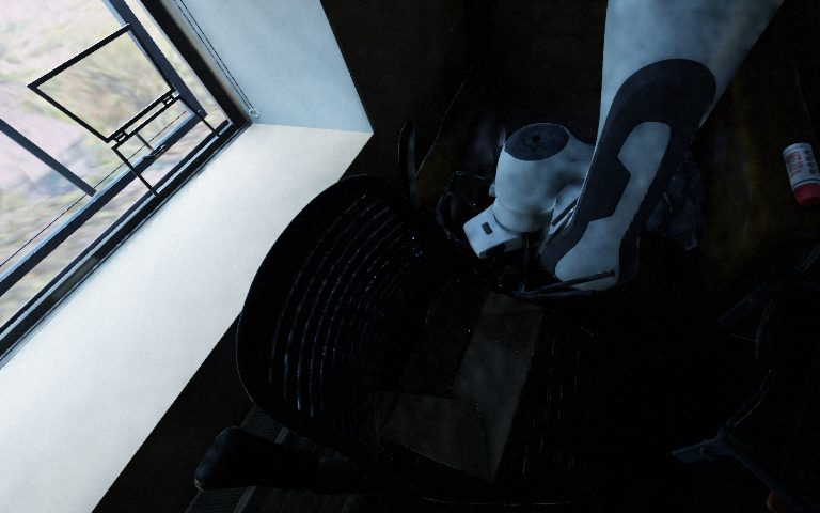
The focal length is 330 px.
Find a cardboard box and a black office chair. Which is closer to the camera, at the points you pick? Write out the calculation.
Cardboard box: at (504, 343), depth: about 63.5 cm
Black office chair: at (385, 344), depth: about 80.0 cm
Compare the depths: 63.5 < 80.0
Closer to the camera: cardboard box
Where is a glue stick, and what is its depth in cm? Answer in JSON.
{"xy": [795, 159], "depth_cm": 57.3}
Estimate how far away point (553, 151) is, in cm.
37.5
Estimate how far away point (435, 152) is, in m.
0.875
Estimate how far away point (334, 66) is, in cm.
73.8
